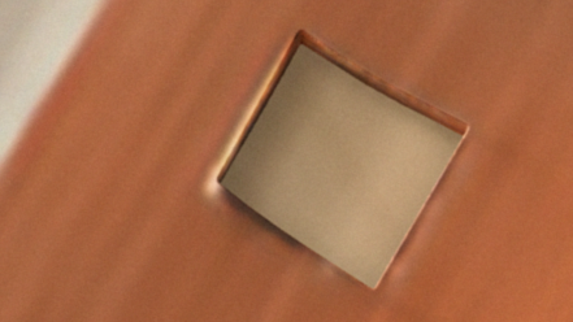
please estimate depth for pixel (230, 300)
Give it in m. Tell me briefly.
Approximately 0.444m.
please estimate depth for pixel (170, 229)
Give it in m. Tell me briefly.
Approximately 0.447m.
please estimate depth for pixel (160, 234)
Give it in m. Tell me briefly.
Approximately 0.446m.
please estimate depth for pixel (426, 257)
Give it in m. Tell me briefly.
Approximately 0.444m.
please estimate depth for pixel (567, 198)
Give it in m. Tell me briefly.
Approximately 0.446m.
